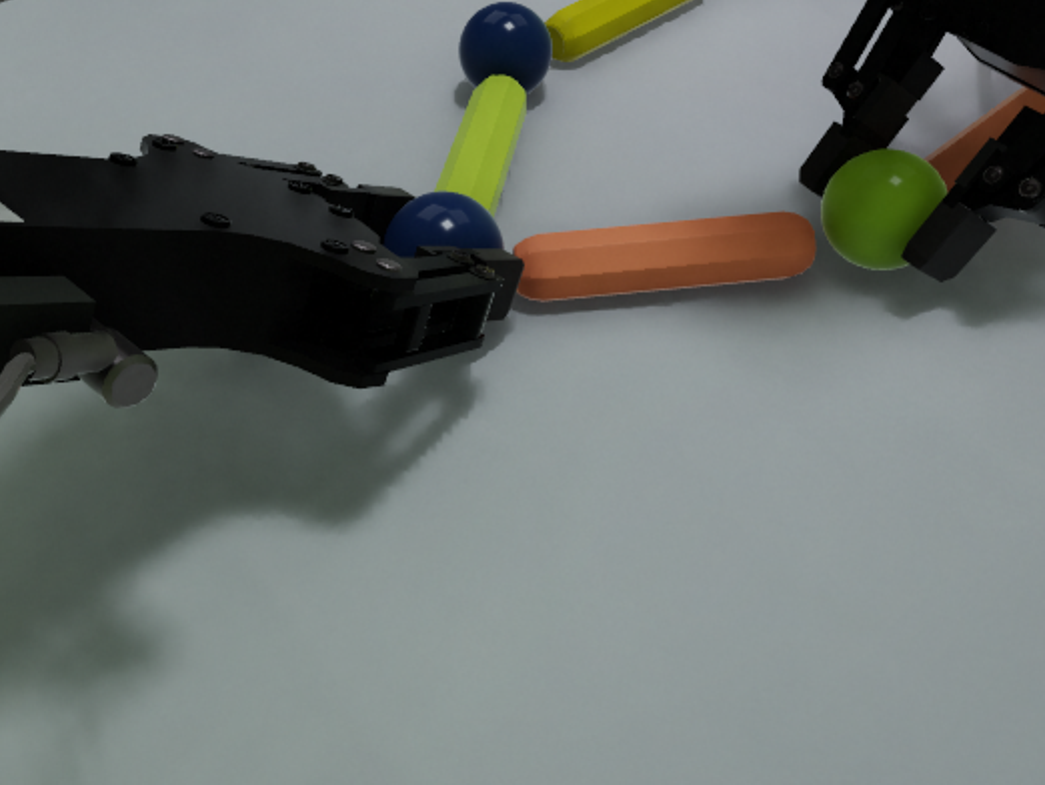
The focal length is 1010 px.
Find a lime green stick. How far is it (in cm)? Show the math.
Pixel: (491, 115)
Edge pixels: (458, 130), (514, 152)
Apparent size = √((514 - 458)² + (152 - 130)²) = 60 px
True size ≈ 1.9 cm
Depth = focal length × true size / apparent size = 1010 × 1.9 / 60 = 32.0 cm
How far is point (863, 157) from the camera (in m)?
0.281
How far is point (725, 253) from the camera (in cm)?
28.1
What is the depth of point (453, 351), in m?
0.238
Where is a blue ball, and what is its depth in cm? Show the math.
Pixel: (495, 47)
Edge pixels: (460, 40), (552, 51)
Apparent size = √((552 - 460)² + (51 - 40)²) = 93 px
True size ≈ 3.2 cm
Depth = focal length × true size / apparent size = 1010 × 3.2 / 93 = 34.8 cm
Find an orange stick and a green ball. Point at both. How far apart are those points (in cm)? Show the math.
Orange stick: at (725, 245), depth ≈ 28.1 cm
Green ball: at (875, 183), depth ≈ 27.3 cm
Offset across the image ≈ 4.2 cm
Depth offset = 28.1 - 27.3 = 0.8 cm
Straight-line distance = √(offset across the image² + depth offset²) = √(4.2² + 0.8²) = 4.3 cm
